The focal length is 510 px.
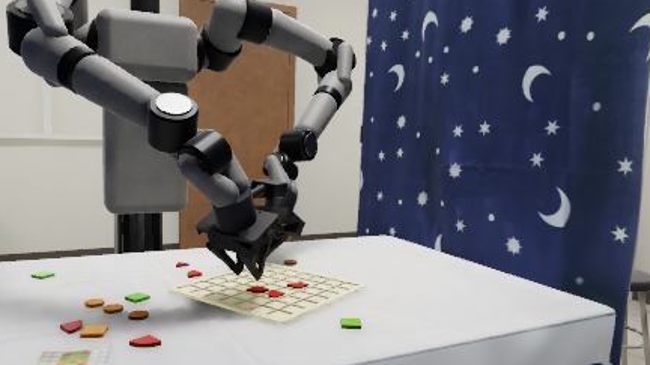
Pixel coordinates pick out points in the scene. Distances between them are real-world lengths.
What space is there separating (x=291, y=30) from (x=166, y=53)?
0.27 meters

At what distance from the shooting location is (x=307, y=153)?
990 millimetres

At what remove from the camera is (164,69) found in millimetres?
1018

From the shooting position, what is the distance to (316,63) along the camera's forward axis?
116.0 cm

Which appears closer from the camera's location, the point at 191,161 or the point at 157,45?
the point at 191,161

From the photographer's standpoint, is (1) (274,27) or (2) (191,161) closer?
(2) (191,161)

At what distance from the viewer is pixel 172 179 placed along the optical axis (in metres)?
1.07

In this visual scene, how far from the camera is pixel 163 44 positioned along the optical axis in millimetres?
1011

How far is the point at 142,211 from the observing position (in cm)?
105.5

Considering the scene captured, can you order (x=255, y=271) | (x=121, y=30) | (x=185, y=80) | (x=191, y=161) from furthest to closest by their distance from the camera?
(x=185, y=80) > (x=121, y=30) > (x=255, y=271) > (x=191, y=161)

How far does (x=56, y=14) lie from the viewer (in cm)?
68.9

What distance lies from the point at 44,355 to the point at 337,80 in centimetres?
79.5

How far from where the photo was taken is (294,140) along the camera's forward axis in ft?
3.23

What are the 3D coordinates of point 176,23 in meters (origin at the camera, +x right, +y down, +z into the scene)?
(-0.303, -0.324, 1.021)

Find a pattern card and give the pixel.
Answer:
(54, 364)

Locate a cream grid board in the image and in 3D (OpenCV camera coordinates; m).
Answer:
(286, 308), at (-0.054, 0.174, 0.691)

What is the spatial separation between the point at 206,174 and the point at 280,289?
0.24 m

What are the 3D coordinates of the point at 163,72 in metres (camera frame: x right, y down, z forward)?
(-0.331, -0.223, 1.020)

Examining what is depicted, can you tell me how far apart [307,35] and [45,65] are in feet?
1.92
